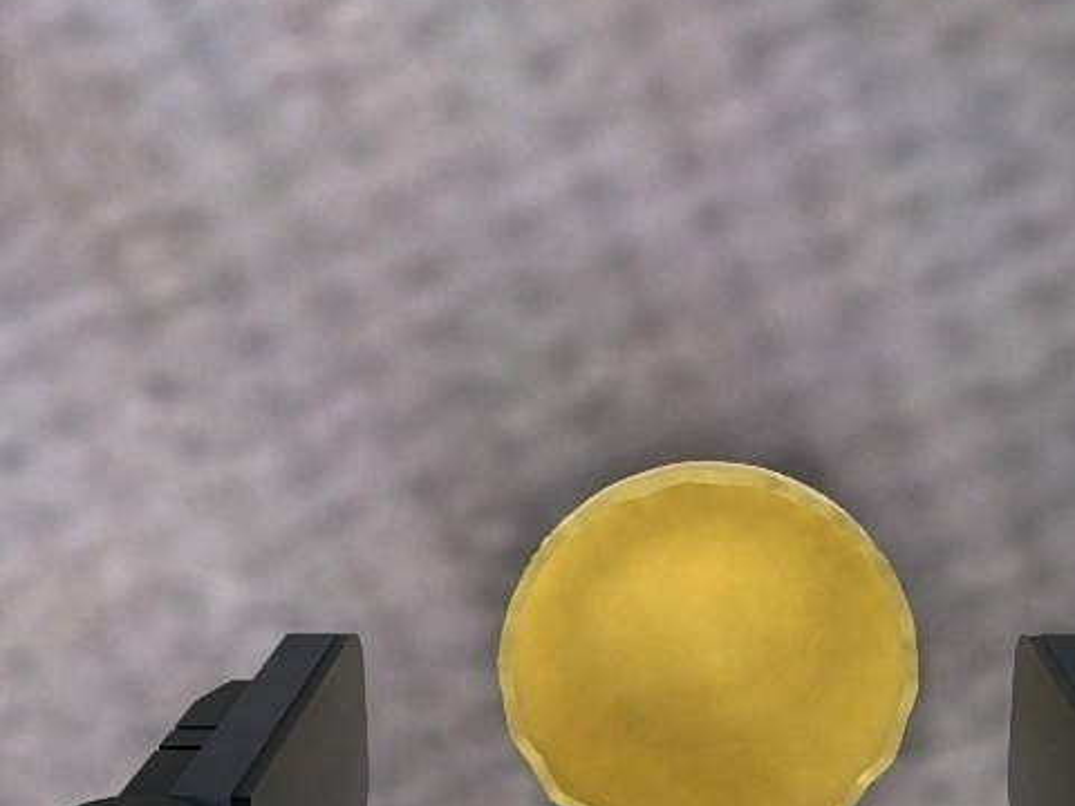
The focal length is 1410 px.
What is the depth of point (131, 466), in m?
0.17
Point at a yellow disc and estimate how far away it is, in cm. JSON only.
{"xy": [706, 587], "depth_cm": 17.3}
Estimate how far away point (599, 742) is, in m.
0.17
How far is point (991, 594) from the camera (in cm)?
17.8
